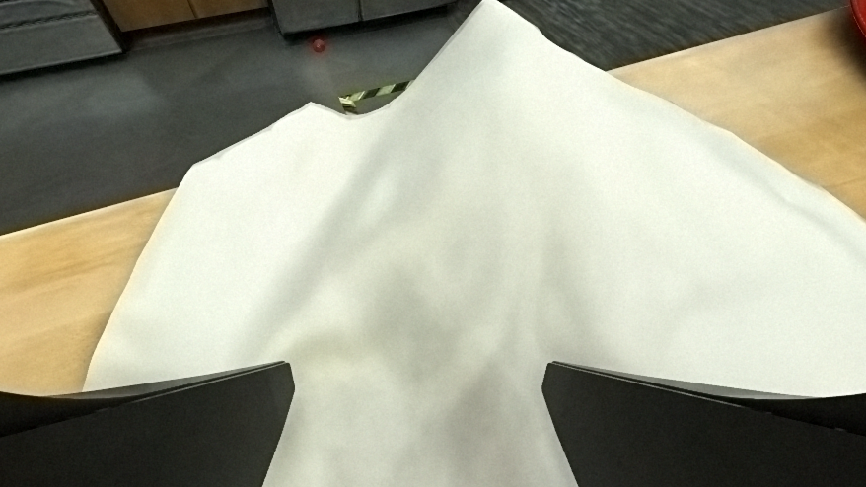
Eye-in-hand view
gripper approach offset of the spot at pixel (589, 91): 10.0 cm
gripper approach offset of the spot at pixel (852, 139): 16.4 cm
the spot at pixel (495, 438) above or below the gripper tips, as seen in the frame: below
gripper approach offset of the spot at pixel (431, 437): 0.6 cm
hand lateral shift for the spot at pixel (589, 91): 7.4 cm to the right
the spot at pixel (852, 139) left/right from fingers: 27.0 cm to the right
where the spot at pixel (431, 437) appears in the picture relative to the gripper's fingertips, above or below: below
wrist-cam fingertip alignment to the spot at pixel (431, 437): 0.5 cm to the right, 3.8 cm down
